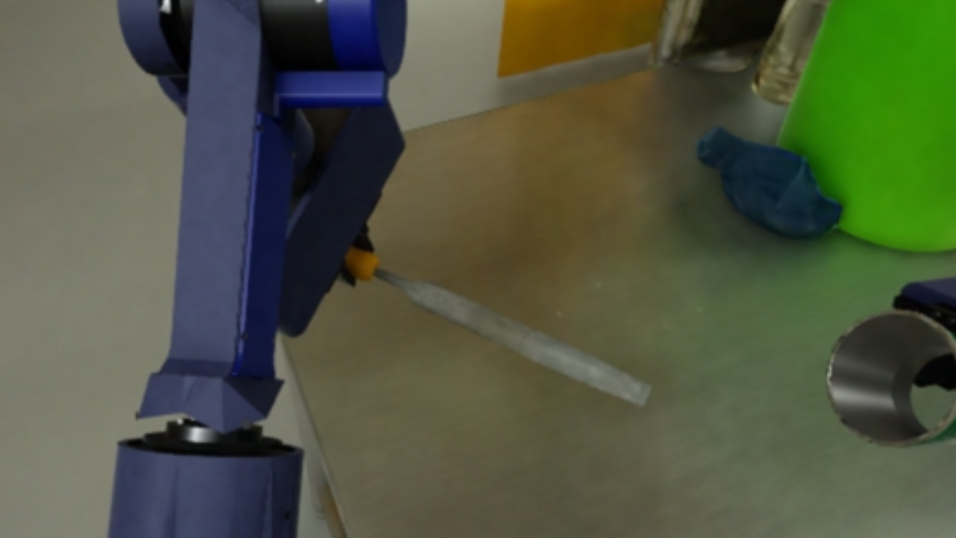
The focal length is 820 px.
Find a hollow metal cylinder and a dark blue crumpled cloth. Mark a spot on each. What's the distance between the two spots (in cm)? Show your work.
Hollow metal cylinder: at (890, 366), depth ≈ 37.7 cm
Dark blue crumpled cloth: at (795, 197), depth ≈ 84.4 cm
Difference in the image plane ≈ 20.2 cm
Depth difference = 84.4 - 37.7 = 46.7 cm
Straight-line distance = √(difference in the image plane² + depth difference²) = √(20.2² + 46.7²) = 50.9 cm
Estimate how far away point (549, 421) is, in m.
0.715
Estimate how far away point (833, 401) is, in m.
0.362
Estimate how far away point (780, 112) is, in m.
1.001
